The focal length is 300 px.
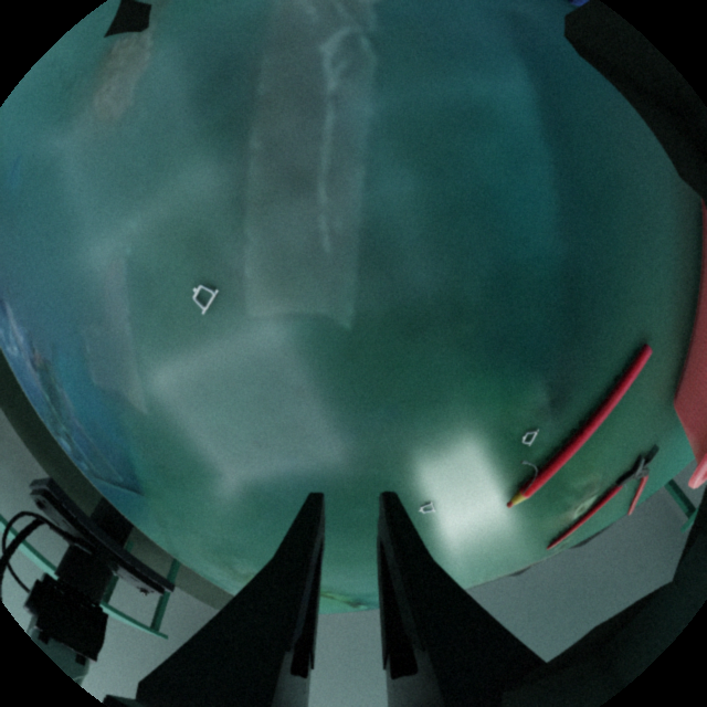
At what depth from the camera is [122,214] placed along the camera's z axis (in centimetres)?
8.9

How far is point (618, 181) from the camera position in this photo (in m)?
0.08

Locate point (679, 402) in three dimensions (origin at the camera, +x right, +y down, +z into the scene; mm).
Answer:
(255, 38, 127)

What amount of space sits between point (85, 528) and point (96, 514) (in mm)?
58

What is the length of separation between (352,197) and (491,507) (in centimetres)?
20.3

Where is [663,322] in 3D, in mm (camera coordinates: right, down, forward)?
(196, -20, 113)

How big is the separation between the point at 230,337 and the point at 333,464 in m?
0.08

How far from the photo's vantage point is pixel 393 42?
65 millimetres

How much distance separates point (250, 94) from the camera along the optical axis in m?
0.07

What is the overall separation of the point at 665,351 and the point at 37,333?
0.41 m

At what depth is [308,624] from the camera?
2.38 inches

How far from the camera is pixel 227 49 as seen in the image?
0.205 feet

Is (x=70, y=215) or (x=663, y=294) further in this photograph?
(x=663, y=294)

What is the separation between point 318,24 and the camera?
0.199 feet

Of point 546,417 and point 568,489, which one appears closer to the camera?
point 546,417

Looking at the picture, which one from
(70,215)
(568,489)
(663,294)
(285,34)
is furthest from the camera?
(568,489)

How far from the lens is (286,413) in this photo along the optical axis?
13.1cm
